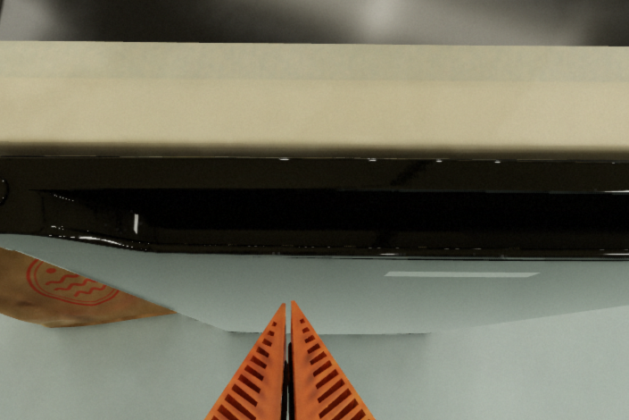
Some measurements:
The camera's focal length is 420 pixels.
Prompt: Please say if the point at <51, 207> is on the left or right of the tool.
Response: left

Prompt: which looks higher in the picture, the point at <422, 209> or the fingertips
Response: the point at <422, 209>

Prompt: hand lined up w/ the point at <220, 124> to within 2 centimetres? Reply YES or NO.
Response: NO

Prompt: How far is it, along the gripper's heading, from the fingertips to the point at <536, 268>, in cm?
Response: about 8.6 centimetres

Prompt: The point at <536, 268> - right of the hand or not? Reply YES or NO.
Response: YES

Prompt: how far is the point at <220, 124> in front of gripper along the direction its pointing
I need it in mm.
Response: about 103 millimetres

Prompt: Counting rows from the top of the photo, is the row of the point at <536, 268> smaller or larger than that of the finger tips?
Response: smaller

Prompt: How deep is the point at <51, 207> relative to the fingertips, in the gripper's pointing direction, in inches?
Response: about 2.9 inches

